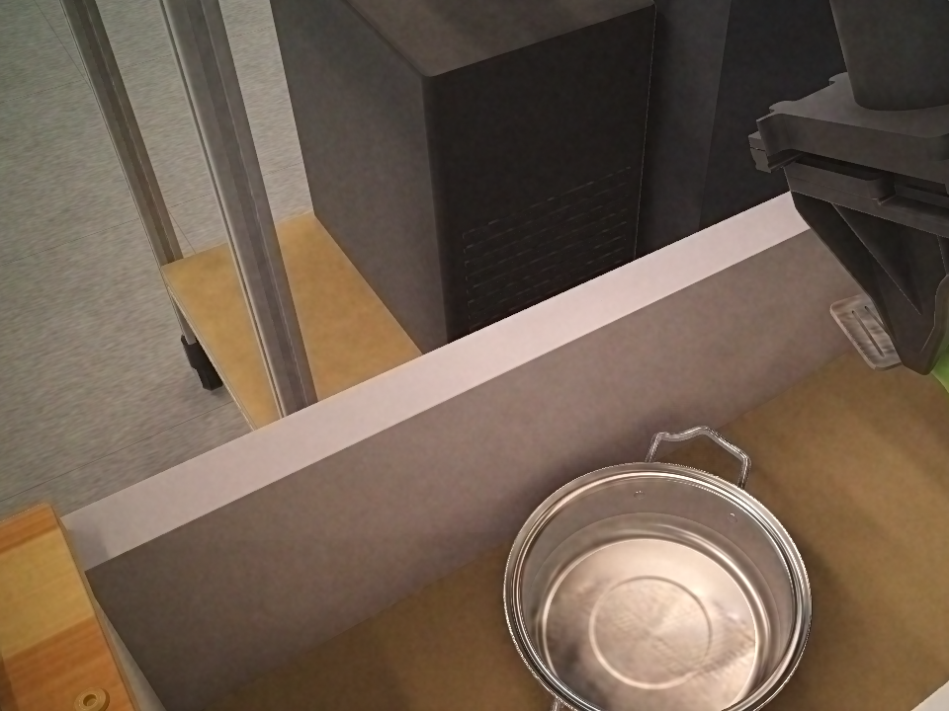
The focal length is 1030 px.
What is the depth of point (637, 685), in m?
0.34
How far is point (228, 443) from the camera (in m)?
0.29
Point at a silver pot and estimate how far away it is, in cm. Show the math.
Position in the image: (640, 542)
Edge pixels: (526, 667), (785, 530)
Span in the image = sqrt((785 - 526)^2 + (667 - 530)^2) = 293 px
Real span: about 9.8 cm
Depth = focal length * real span / span in the image = 1030 * 9.8 / 293 = 34.5 cm
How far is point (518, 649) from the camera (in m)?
0.31
